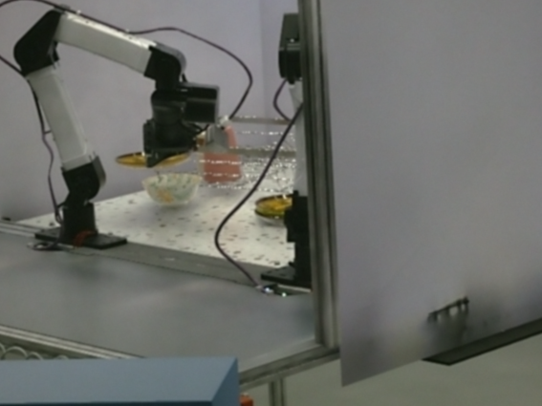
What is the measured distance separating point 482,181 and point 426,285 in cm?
20.5

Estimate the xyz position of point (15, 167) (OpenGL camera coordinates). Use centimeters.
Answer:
(-50.9, 7.0, -460.0)

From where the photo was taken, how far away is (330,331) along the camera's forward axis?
11.510 feet

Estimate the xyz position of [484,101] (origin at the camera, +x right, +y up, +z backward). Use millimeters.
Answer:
(344, 164, -3726)

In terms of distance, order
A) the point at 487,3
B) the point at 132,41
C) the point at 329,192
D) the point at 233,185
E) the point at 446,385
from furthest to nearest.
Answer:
the point at 446,385 > the point at 233,185 > the point at 132,41 > the point at 487,3 > the point at 329,192

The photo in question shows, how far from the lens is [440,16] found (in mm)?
3627

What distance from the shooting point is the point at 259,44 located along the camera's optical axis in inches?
197.81

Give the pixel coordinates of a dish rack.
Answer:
[259,150]

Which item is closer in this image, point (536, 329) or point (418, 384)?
point (536, 329)

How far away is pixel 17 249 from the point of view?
4.294 m

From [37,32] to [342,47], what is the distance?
928 millimetres

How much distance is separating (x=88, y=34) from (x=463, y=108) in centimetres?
86.0

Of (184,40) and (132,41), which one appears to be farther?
(184,40)

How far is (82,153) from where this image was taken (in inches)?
168.60

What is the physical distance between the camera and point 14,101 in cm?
458.1

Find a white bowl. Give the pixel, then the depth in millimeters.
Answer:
(178, 190), 4561 millimeters

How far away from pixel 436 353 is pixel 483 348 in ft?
0.295

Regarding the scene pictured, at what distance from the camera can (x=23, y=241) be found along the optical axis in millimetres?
4365

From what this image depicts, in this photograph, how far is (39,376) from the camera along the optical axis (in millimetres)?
2535
